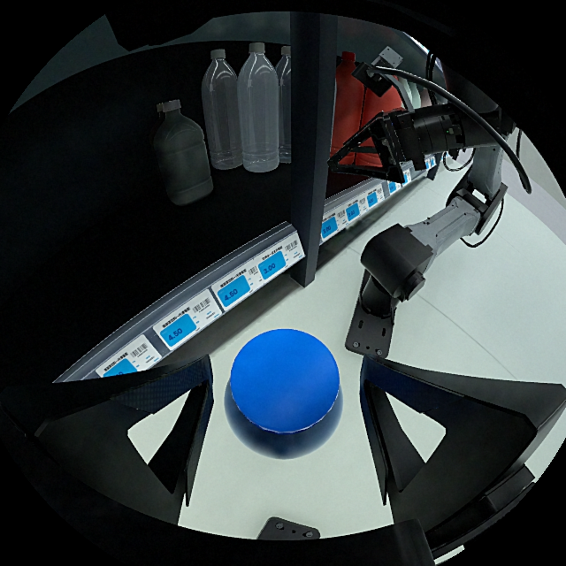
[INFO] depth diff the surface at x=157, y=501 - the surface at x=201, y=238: -28.9 cm.
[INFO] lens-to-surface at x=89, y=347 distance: 20.2 cm.
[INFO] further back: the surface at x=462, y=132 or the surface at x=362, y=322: The surface at x=362, y=322.
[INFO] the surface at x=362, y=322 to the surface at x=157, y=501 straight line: 34.2 cm.
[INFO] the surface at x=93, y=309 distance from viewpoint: 23.6 cm.
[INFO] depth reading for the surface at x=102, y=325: 22.2 cm.
